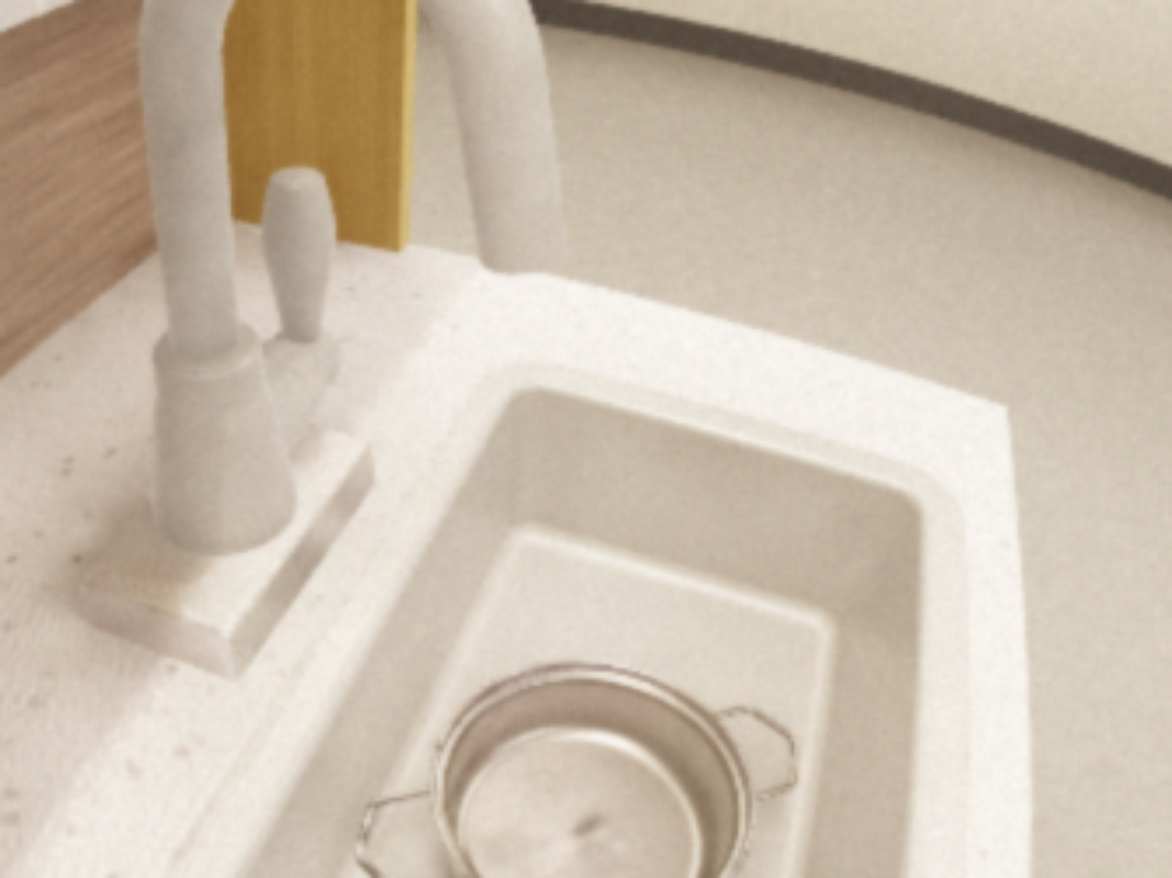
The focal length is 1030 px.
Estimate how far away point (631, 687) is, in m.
0.332
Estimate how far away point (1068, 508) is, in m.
1.331
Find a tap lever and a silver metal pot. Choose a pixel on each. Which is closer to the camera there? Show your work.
Tap lever: at (295, 225), depth ≈ 27.7 cm
Silver metal pot: at (547, 757), depth ≈ 34.1 cm
Compare the depths: 27.7 < 34.1
Closer to the camera: tap lever
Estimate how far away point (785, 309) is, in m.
1.662
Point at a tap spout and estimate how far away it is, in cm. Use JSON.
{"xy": [498, 113], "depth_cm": 18.1}
